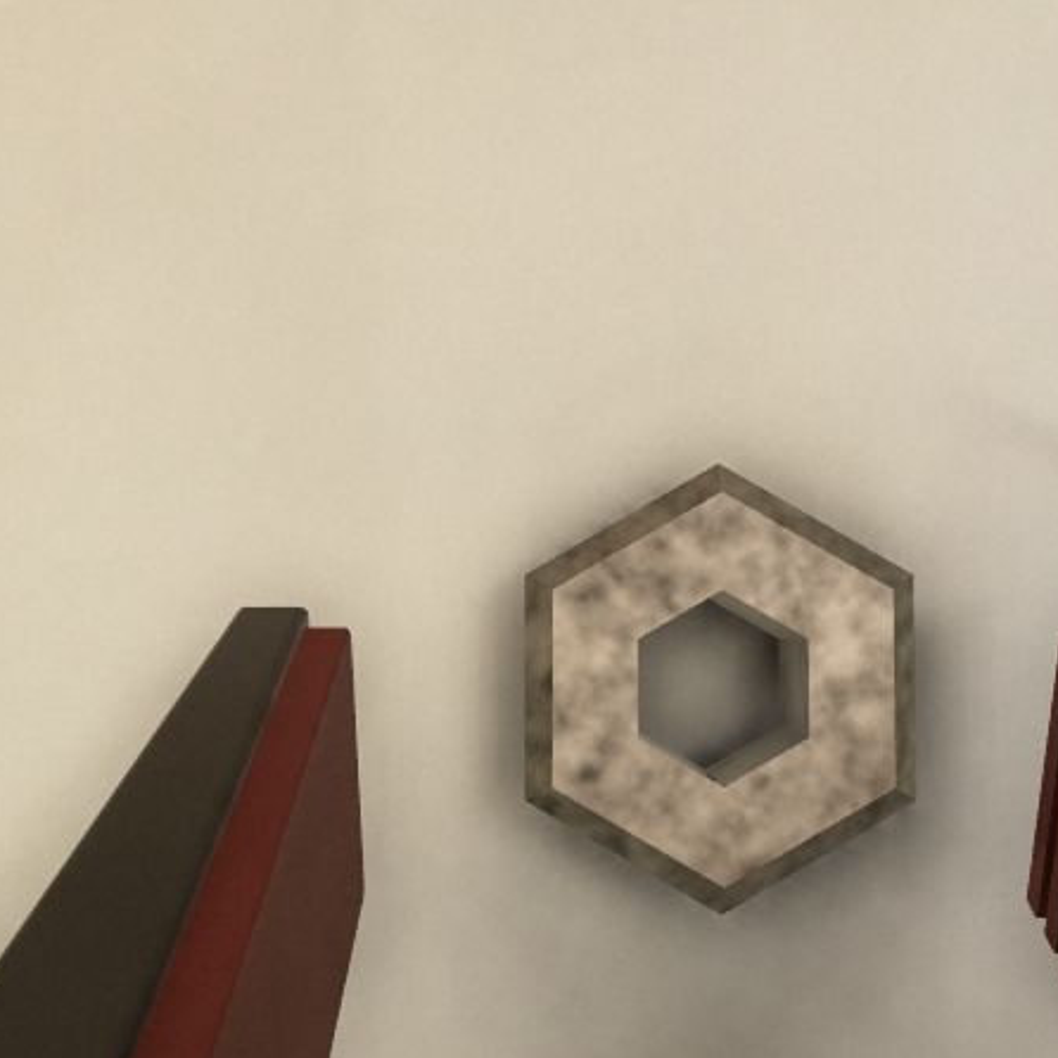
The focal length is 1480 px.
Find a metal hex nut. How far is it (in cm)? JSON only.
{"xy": [831, 641], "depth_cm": 11.3}
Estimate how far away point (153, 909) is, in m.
0.07
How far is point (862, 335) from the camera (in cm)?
13.0
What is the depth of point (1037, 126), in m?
0.13
